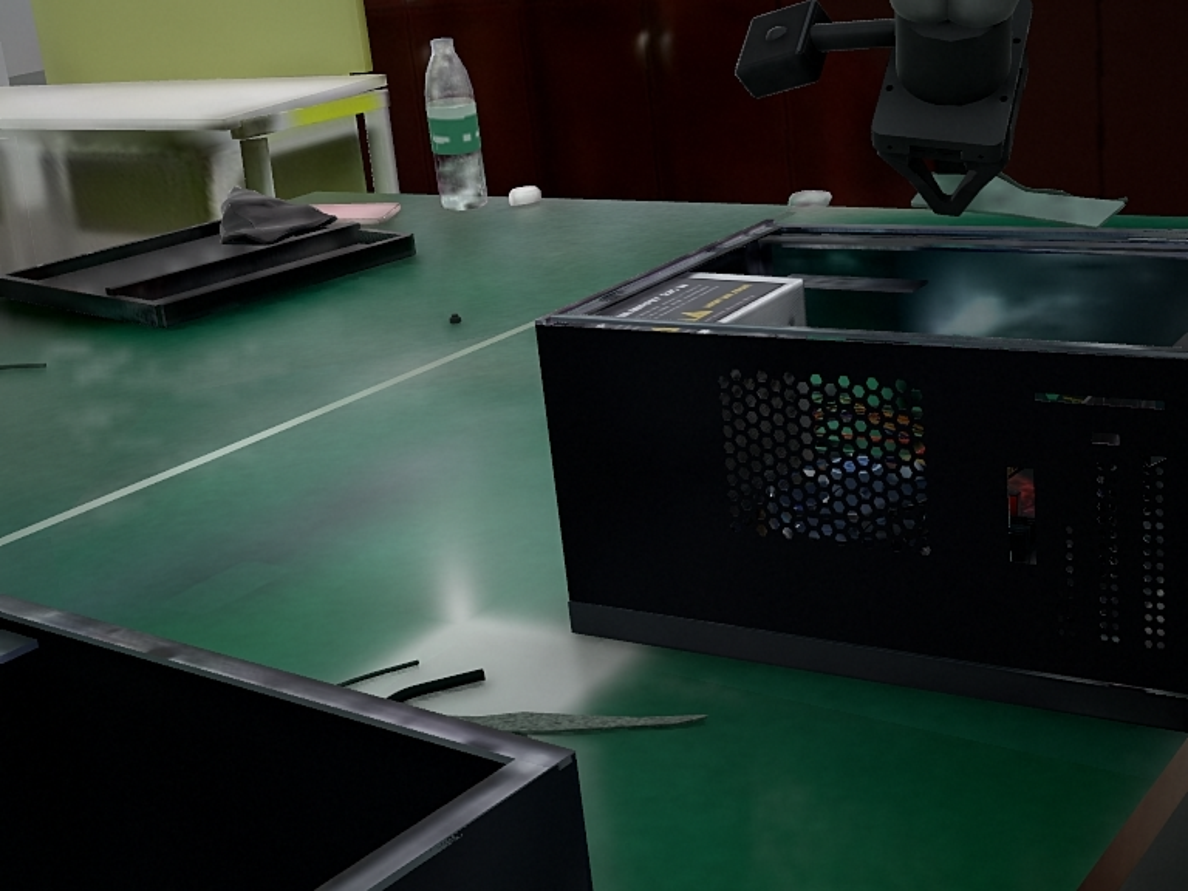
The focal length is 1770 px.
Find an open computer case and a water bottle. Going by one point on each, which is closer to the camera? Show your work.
Open computer case: pixel (669, 359), depth ≈ 90.7 cm
Water bottle: pixel (464, 189), depth ≈ 226.4 cm
Compare the depths: 90.7 < 226.4
Closer: open computer case
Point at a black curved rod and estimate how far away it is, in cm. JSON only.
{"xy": [436, 686], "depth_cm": 94.8}
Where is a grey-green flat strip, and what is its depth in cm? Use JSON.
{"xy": [1066, 204], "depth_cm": 95.8}
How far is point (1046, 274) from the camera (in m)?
1.074
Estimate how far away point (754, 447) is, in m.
0.979
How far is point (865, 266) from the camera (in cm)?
113.6
